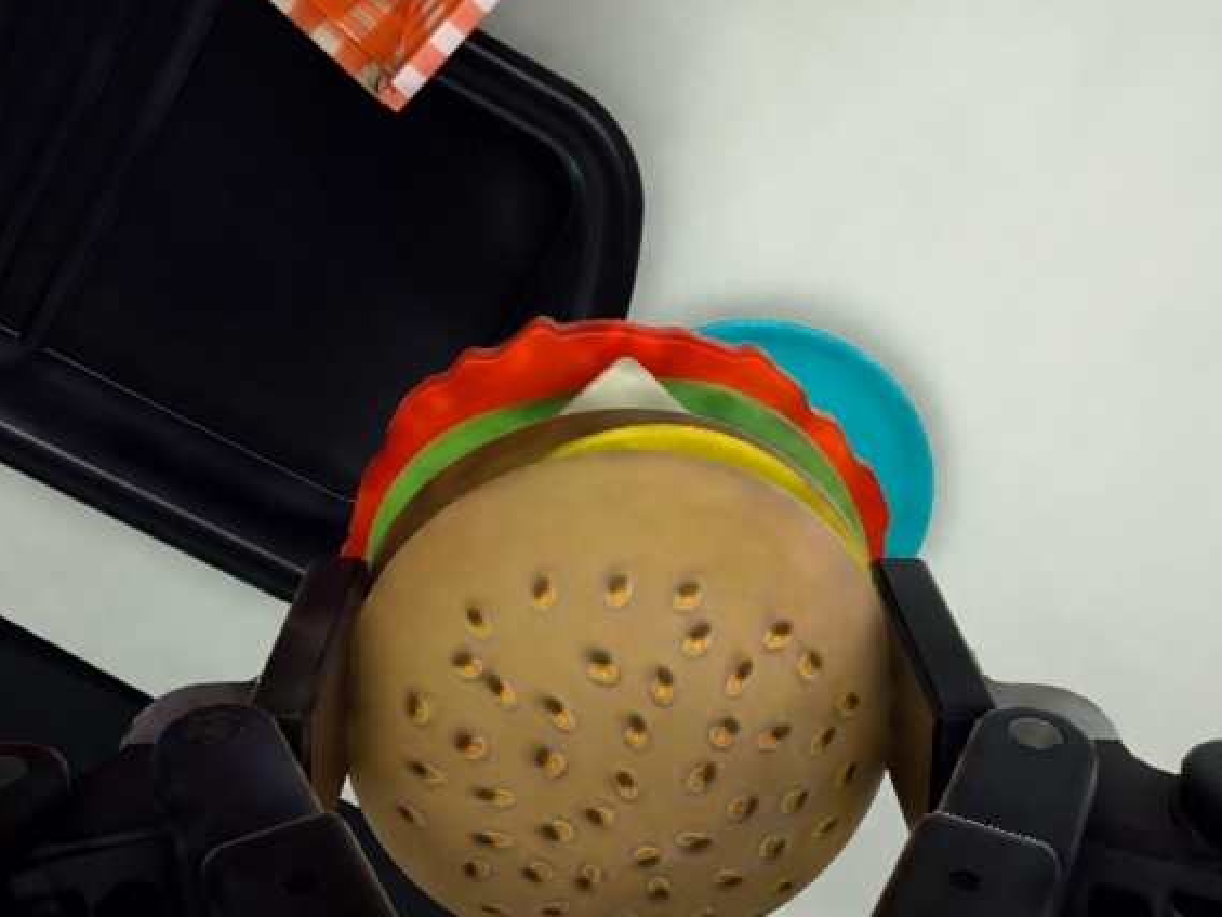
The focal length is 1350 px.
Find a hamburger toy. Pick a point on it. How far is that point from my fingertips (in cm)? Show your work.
Where the fingertips would meet: pixel (617, 606), depth ≈ 18.2 cm
Hamburger toy: pixel (548, 693), depth ≈ 14.6 cm
Ahead = object depth − fingertip depth = 14.6 − 18.2 = -3.6 cm
Right of the fingertips ≈ -0.8 cm
Down from the fingertips ≈ 0.1 cm
Total distance = √(ahead² + right² + down²) = √((-3.6)² + (-0.8)² + 0.1²) = 3.7 cm
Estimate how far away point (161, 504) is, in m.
0.340
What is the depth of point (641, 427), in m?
0.162
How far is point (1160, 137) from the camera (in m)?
0.345
